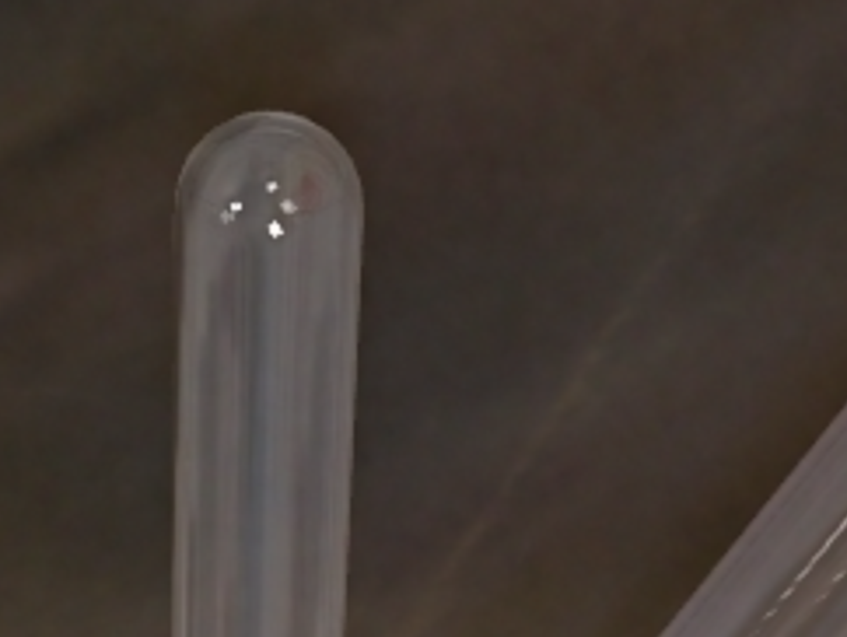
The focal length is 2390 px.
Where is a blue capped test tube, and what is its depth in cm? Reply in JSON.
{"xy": [232, 225], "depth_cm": 13.9}
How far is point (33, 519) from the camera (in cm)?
16.5
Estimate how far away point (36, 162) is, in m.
0.15
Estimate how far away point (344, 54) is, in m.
0.14
